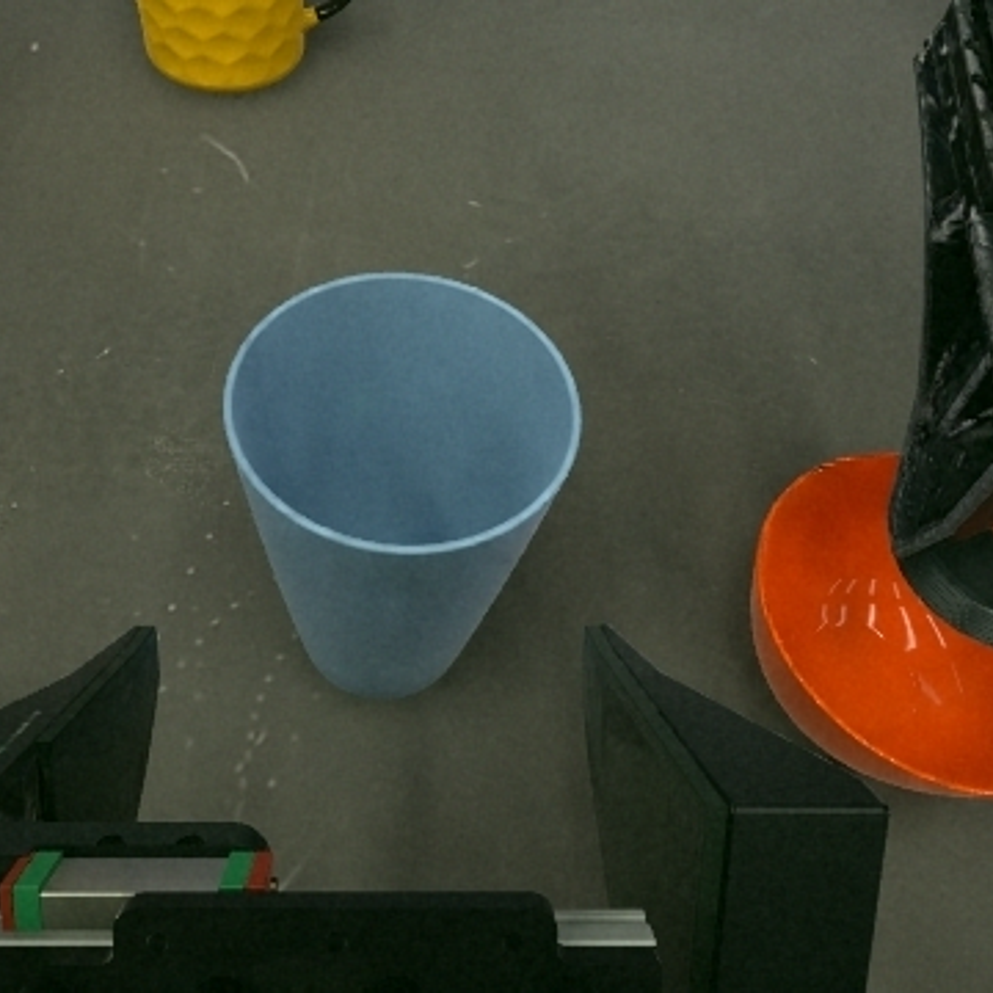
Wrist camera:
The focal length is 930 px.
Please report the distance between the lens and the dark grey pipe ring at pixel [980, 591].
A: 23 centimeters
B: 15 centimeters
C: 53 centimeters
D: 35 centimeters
A

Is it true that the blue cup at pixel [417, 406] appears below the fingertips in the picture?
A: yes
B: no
B

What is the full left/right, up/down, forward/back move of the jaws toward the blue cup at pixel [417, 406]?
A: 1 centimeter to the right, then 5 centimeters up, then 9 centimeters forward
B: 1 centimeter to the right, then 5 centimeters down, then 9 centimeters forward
A

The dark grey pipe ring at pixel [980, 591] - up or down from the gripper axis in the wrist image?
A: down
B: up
B

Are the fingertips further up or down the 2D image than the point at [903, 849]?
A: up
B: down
A

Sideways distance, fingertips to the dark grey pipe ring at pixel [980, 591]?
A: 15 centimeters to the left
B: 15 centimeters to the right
B

